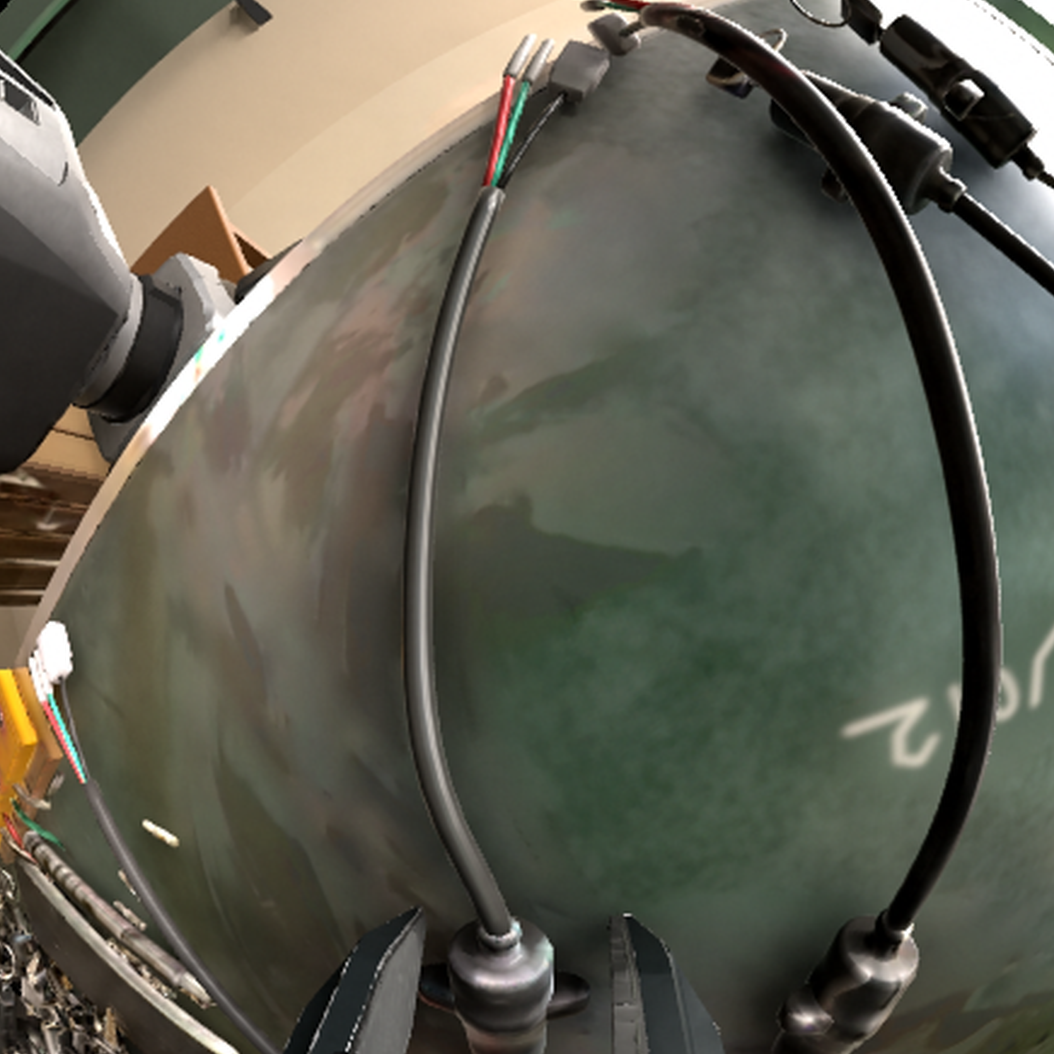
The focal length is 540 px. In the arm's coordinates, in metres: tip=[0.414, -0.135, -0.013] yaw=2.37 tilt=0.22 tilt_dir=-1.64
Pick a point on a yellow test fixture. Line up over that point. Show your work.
Yellow test fixture: pixel (8, 745)
Spot straight below the gripper: (523, 909)
Offset right in the picture ≈ -0.224 m
Offset up in the picture ≈ 0.008 m
Picture right, in the arm's axes = (cos(yaw), sin(yaw)) = (cos(2.37), sin(2.37)) = (-0.717, 0.697)
Picture up, in the arm's axes = (-sin(yaw), cos(yaw)) = (-0.697, -0.717)
Move = offset right × picture right + offset up × picture up = -0.224 × (-0.717, 0.697) + 0.008 × (-0.697, -0.717) = (0.155, -0.162) m
New position = tip + move = (0.414, -0.135) + (0.155, -0.162) = (0.569, -0.297) m
Length of the move = √(0.155² + (-0.162)²) = 0.224 m
Lined up already (within 0.02 m)? 0.224 ≥ 0.02, so no
